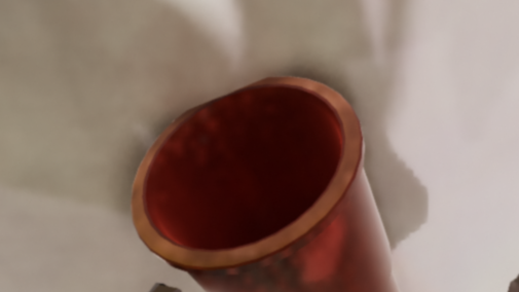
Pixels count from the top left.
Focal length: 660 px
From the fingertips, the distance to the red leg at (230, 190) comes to 1.3 inches.
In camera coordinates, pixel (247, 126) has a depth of 5.6 inches.
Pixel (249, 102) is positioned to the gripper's left.
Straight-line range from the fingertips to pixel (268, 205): 1.2 inches.
